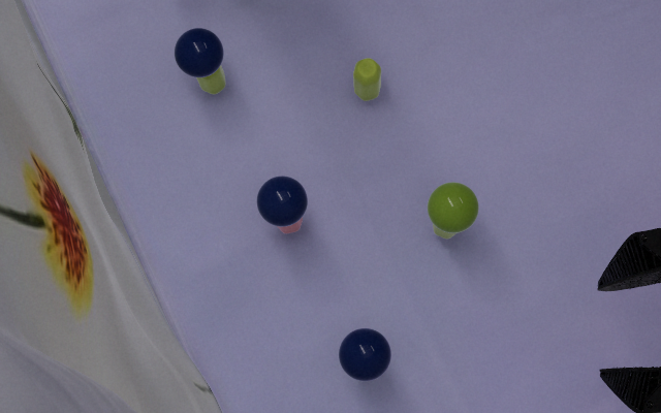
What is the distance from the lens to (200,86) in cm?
84.8

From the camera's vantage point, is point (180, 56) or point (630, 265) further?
point (180, 56)

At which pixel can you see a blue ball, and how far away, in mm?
(282,201), 755 mm

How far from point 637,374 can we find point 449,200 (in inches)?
6.69

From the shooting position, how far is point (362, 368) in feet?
2.397

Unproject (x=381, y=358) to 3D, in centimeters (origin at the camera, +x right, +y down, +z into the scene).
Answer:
(3.3, 9.9, 73.3)

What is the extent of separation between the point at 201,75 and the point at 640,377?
35.9 cm

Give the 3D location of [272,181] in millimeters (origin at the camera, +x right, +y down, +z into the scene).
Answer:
(-39, -17, 764)

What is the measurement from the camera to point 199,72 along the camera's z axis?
2.593 ft

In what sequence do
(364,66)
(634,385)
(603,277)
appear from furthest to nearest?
1. (364,66)
2. (603,277)
3. (634,385)

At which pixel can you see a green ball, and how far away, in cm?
(444, 203), 75.1 cm

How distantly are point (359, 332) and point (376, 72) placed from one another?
193 millimetres

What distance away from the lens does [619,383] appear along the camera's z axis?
673 millimetres

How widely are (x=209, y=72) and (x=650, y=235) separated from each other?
322 mm

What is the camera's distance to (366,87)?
820mm

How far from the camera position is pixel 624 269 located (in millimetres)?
680

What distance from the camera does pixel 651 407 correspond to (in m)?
0.643

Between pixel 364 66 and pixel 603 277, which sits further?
pixel 364 66

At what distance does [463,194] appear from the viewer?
0.753m
